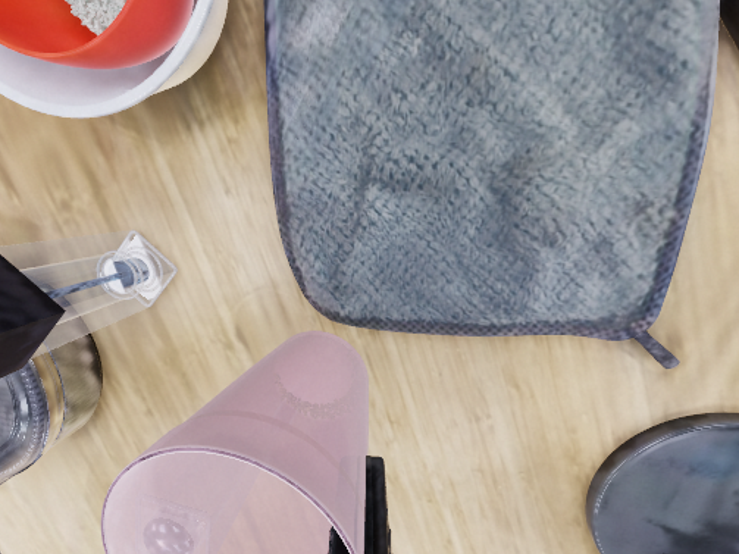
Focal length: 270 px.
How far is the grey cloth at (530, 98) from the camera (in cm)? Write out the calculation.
Physical size ~ 21.9 cm
Edges: (266, 83), (712, 109)
Size in the image = sqrt((712 - 266)**2 + (109 - 83)**2) = 447 px
Depth = focal length * physical size / size in the image = 270 * 21.9 / 447 = 13.2 cm
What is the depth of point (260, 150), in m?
0.17
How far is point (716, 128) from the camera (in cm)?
13.8
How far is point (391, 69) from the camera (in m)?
0.14
